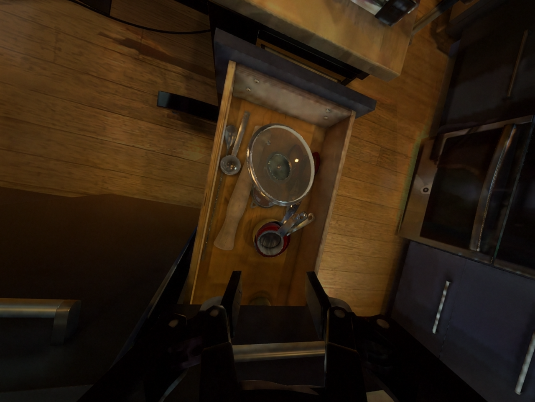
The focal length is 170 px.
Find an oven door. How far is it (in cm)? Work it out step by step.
Position in the image: (466, 178)
Endpoints: (443, 249), (479, 126)
Apparent span = √((479 - 443)² + (249 - 126)²) = 128 px
Physical span ≈ 73.6 cm
Distance from the camera = focal length × physical span / apparent span = 170 × 73.6 / 128 = 97.7 cm
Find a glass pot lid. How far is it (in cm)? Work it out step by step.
Position in the image: (279, 171)
Endpoints: (261, 126), (299, 202)
Apparent span = √((299 - 261)² + (202 - 126)²) = 85 px
Physical span ≈ 17.0 cm
Distance from the camera = focal length × physical span / apparent span = 170 × 17.0 / 85 = 34.0 cm
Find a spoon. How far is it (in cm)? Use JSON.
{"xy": [230, 131], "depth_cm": 36.9}
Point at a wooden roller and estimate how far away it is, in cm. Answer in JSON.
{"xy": [222, 243], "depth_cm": 35.7}
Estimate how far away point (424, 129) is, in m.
1.296
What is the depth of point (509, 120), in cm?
85.0
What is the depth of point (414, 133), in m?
1.279
